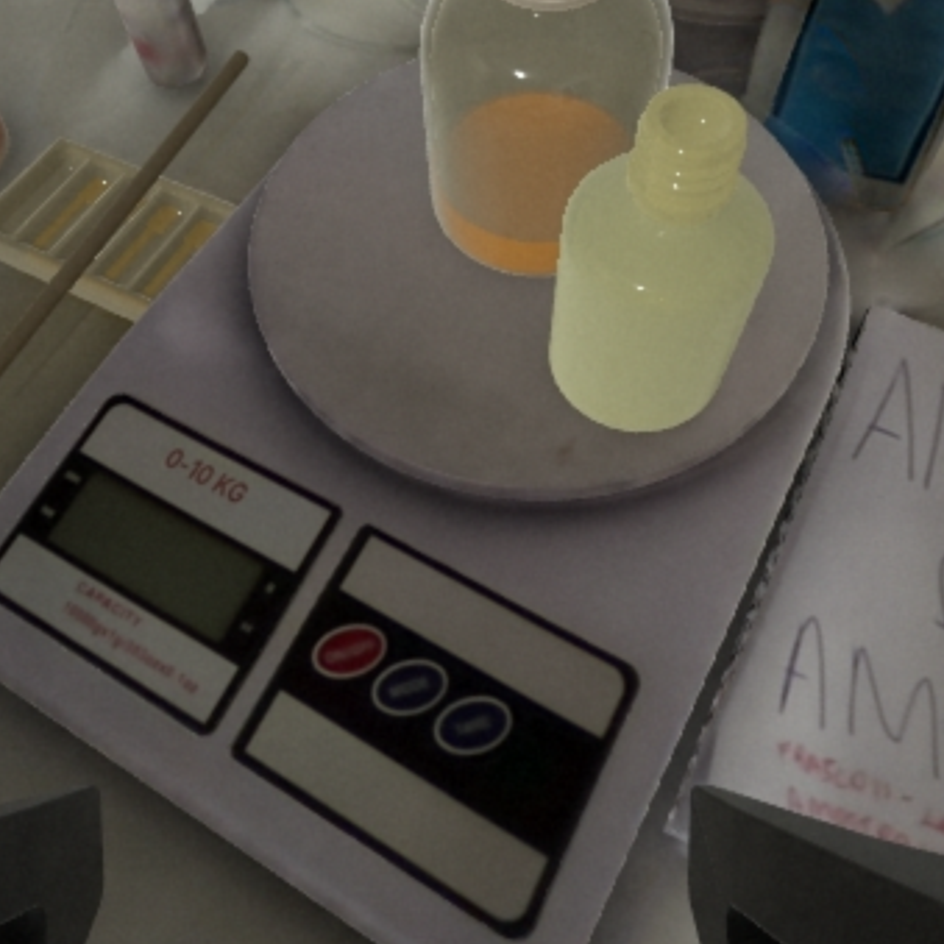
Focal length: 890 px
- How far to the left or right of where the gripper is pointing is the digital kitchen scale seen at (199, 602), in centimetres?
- left by 5.1 centimetres
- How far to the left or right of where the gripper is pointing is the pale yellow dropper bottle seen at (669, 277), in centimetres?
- right by 4.5 centimetres
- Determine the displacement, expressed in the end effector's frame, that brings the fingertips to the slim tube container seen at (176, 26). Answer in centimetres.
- left by 8.8 centimetres, up by 16.1 centimetres, forward by 21.2 centimetres
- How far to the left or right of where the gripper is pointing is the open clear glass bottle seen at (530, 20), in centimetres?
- right by 2.2 centimetres
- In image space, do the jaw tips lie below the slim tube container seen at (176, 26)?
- yes
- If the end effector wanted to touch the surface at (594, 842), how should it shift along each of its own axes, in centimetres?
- right by 3.4 centimetres, down by 4.0 centimetres, forward by 6.3 centimetres
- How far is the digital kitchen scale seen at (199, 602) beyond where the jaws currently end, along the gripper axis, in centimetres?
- ~9.5 centimetres
